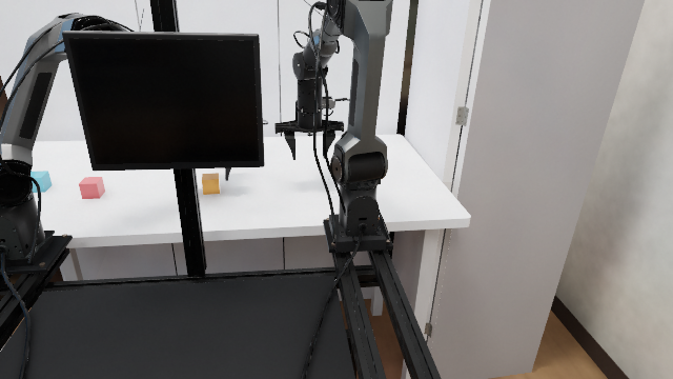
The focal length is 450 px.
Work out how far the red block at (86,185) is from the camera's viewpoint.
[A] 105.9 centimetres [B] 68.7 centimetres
A
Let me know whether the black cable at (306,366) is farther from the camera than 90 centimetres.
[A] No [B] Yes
A
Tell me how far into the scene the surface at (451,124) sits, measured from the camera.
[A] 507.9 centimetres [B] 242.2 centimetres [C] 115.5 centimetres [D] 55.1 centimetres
C
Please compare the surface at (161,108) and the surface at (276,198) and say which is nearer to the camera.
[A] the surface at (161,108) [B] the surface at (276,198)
A
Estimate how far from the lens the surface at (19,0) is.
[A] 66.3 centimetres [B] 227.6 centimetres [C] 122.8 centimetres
C
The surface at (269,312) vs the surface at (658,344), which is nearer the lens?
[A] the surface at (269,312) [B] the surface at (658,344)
A
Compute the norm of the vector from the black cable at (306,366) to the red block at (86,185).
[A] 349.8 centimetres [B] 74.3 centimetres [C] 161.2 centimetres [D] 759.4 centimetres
B
